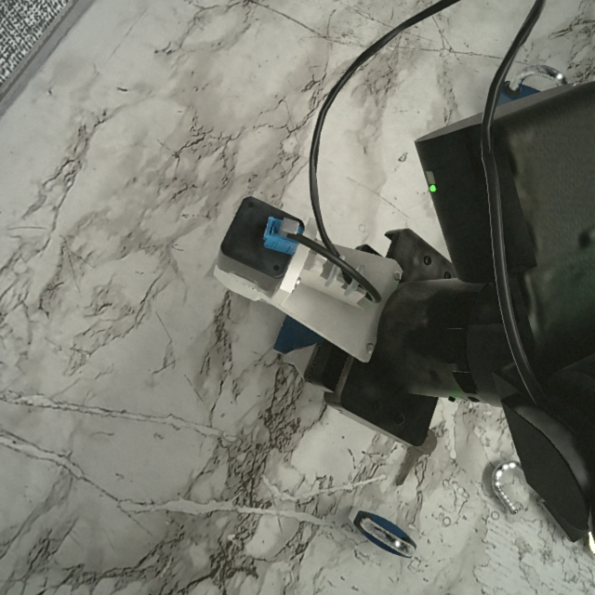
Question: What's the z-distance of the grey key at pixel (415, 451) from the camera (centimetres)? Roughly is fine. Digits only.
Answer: 38

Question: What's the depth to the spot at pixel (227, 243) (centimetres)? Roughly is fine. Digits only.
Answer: 26

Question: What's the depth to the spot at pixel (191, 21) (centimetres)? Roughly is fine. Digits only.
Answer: 47

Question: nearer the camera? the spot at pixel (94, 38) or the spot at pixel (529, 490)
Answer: spot at pixel (529, 490)

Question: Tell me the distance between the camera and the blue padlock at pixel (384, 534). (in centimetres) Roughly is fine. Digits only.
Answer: 31

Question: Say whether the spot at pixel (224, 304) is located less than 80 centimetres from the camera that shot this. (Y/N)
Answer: Y

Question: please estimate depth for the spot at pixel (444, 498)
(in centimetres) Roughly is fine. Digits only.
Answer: 37

